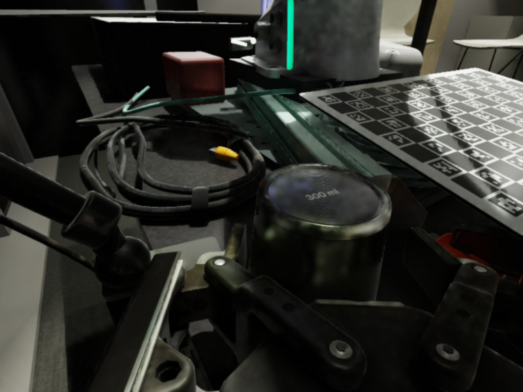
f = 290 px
Figure out the distance from the fingertips to the checkered calibration board at x=455, y=144. Answer: ~13.3 centimetres.
how far left or right do the fingers have to go to be in line with pixel x=109, y=148 Answer: Left by 18.6 centimetres.
What's the fingertip-to-target distance if the target is the cable coil at x=159, y=203? Answer: ~12.6 centimetres.
Which direction, up or down in its own view, must the hand go to point right at pixel x=109, y=148? Answer: Up.
how much further does the gripper need to advance to be level with pixel x=318, y=35 Answer: ~21.9 centimetres.
How far to go forward till I'm level with pixel x=161, y=174? Answer: ~11.4 centimetres.
Does aligning the hand with pixel x=161, y=174 involve moving right? Yes or no? Answer: No.
Tell me the up/down offset of pixel x=318, y=35 relative to the end effector's line of sight in the wrist image. Answer: Up by 13.9 centimetres.
